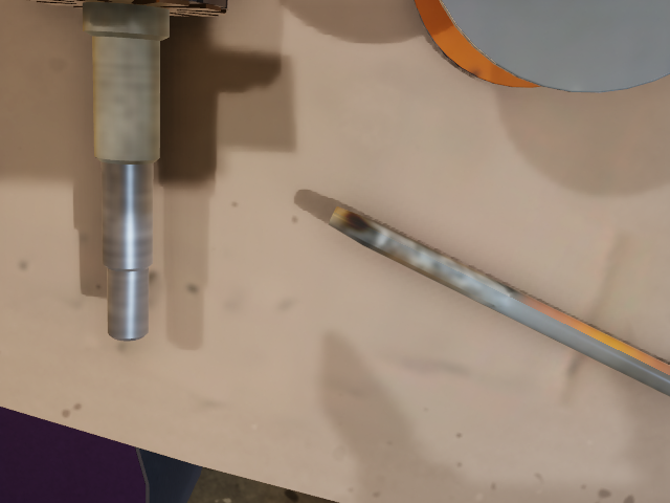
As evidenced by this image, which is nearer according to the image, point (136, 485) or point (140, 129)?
point (140, 129)

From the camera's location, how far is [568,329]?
0.177 meters

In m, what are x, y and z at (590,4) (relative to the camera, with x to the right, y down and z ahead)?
(0.043, -0.041, 0.122)

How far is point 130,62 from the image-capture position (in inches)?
6.41

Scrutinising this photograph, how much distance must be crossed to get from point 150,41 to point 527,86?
0.300 feet

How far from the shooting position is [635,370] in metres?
0.177

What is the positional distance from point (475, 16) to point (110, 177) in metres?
0.092

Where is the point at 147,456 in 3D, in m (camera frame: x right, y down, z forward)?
(-0.163, 0.178, 0.639)

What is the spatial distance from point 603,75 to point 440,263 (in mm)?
66

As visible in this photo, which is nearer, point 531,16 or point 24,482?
point 531,16

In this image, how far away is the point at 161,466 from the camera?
66.8cm

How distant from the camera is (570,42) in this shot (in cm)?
12.4

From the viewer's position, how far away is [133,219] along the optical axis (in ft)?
0.567

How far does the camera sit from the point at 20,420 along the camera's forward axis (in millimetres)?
628

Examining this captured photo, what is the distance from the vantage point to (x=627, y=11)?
12.2cm

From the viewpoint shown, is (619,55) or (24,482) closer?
(619,55)

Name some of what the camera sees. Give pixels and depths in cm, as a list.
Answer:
- grey motor rotor (114, 53): 16.2 cm
